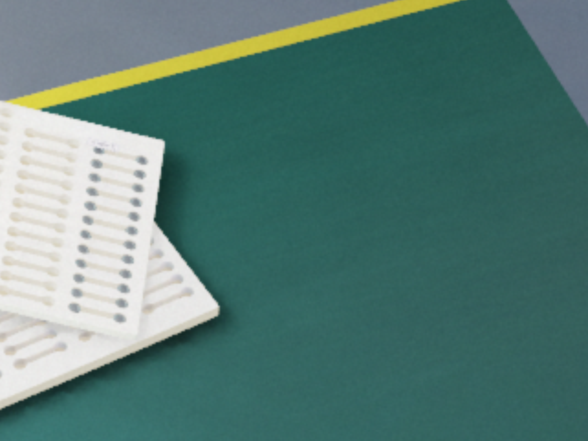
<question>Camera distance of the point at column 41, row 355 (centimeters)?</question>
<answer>274</answer>
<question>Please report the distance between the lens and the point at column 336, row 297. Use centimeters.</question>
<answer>282</answer>
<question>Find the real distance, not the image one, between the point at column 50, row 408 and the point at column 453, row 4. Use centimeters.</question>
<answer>58</answer>
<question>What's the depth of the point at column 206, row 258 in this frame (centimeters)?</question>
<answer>284</answer>
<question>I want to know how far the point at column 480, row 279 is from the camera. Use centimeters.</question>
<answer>284</answer>
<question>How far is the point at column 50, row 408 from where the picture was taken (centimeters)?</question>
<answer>273</answer>
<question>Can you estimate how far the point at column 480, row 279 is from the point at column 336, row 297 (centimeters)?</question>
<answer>12</answer>
